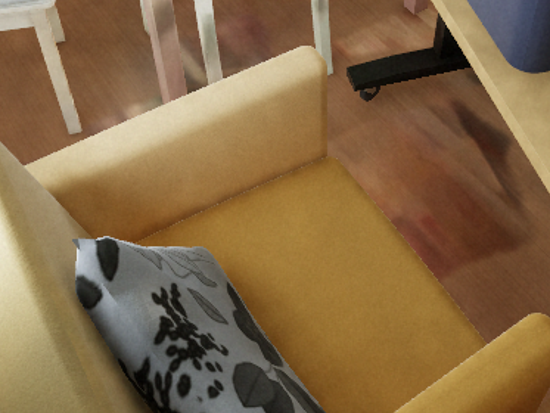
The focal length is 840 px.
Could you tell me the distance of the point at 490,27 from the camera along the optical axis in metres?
1.42

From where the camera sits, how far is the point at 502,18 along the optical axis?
135.6cm

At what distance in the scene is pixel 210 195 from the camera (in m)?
1.58

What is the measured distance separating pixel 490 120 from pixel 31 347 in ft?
5.37

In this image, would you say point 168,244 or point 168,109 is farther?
point 168,244

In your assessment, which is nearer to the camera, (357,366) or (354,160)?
(357,366)

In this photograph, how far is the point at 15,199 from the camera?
1.11m

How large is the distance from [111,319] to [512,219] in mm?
1304

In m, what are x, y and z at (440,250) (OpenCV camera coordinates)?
(0.403, 0.106, 2.040)

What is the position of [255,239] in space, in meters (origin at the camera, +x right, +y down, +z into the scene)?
(-0.034, 0.059, 1.528)

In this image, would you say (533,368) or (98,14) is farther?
(98,14)

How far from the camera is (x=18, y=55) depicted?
251.1cm

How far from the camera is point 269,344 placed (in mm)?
1292

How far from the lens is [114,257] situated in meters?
1.09

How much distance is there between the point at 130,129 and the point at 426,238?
0.91 meters

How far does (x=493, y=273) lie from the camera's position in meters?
1.99

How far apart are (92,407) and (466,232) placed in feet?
4.39
